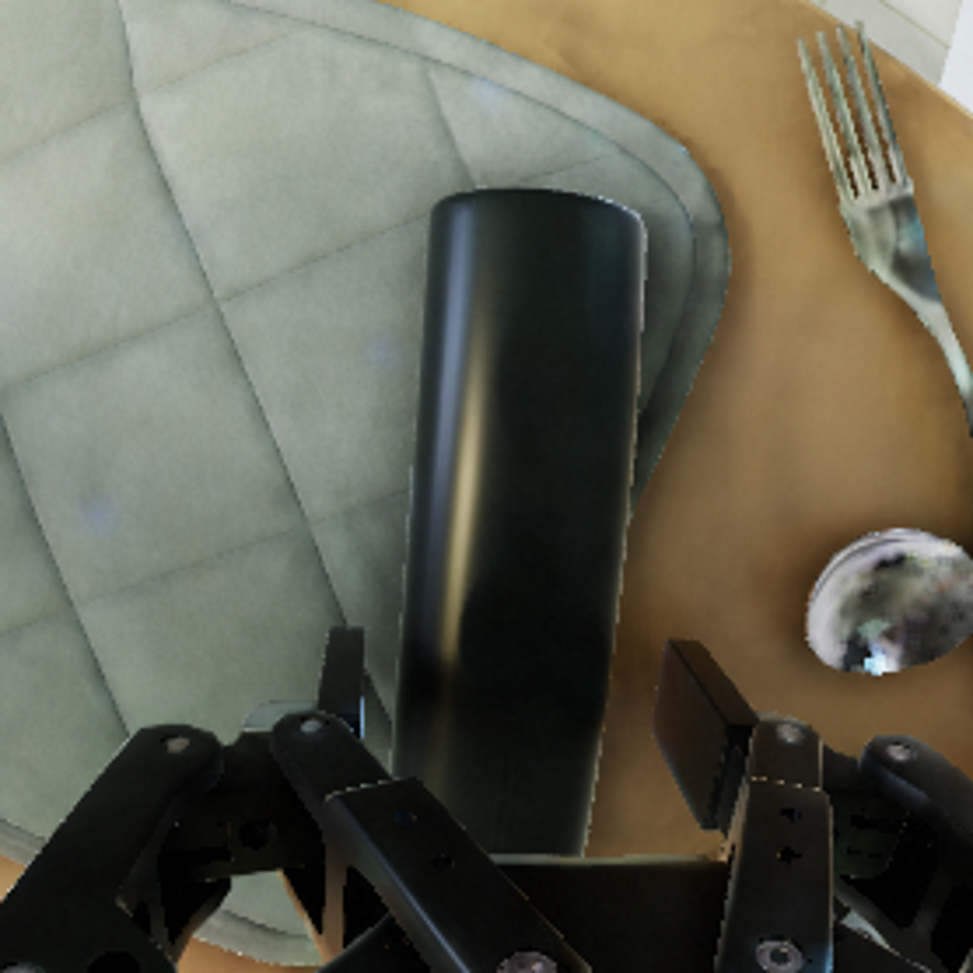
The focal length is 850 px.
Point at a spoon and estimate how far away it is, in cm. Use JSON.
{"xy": [873, 593], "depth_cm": 17.7}
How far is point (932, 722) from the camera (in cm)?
18.5
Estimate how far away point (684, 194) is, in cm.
16.0
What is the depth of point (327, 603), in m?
0.177
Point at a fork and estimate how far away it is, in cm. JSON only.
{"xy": [876, 215], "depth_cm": 15.9}
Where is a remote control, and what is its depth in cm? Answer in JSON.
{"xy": [498, 708], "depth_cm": 15.6}
